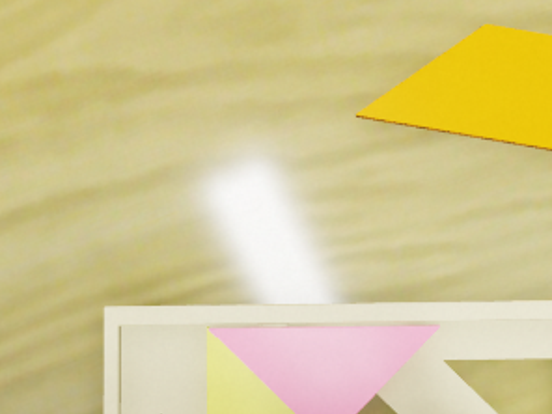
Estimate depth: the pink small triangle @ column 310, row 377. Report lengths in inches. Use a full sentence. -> The camera sees the pink small triangle @ column 310, row 377 at a depth of 6 inches.
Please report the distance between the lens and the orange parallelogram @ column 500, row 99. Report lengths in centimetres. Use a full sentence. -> The camera sees the orange parallelogram @ column 500, row 99 at a depth of 17 centimetres.
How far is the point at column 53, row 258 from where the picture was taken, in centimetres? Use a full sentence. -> The depth of the point at column 53, row 258 is 17 centimetres.
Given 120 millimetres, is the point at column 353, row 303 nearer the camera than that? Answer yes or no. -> No.
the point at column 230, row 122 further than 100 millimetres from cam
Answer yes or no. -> Yes.
